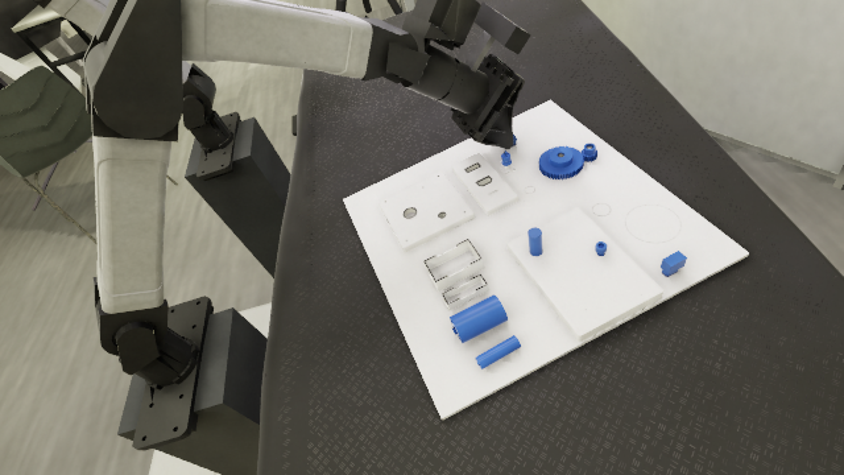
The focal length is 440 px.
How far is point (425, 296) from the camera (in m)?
0.56
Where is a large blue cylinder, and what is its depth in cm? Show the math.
Pixel: (489, 306)
Edges: (453, 331), (503, 306)
Span in the image = √((503 − 453)² + (331 − 306)²) = 56 px
True span ≈ 6.2 cm
Depth = focal length × true span ÷ span in the image = 440 × 6.2 ÷ 56 = 48.7 cm
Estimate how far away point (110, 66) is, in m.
0.34
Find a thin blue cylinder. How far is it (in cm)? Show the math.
Pixel: (484, 362)
Edges: (477, 364), (518, 340)
Span in the image = √((518 − 477)² + (364 − 340)²) = 48 px
True span ≈ 5.1 cm
Depth = focal length × true span ÷ span in the image = 440 × 5.1 ÷ 48 = 46.8 cm
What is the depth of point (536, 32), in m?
0.90
